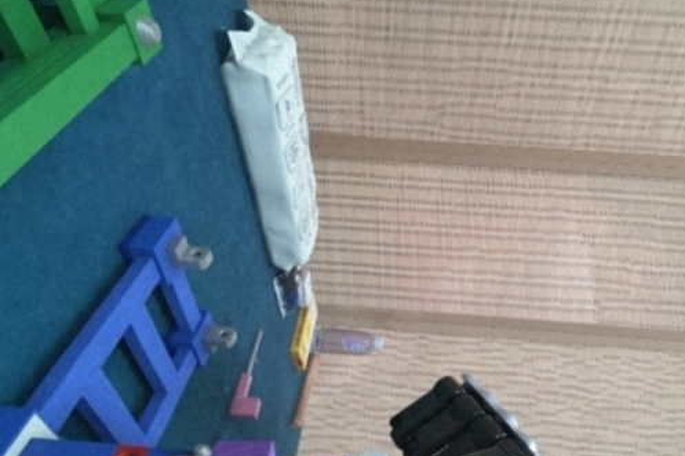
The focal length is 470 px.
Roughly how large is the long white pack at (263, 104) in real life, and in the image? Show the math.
Real span ≈ 35.2 cm
Opposite edges: (251, 11), (287, 271)
Apparent span = √((287 − 251)² + (271 − 11)²) = 262 px
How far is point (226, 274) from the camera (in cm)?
59.0
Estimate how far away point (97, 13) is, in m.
0.281
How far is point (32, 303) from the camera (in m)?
0.292
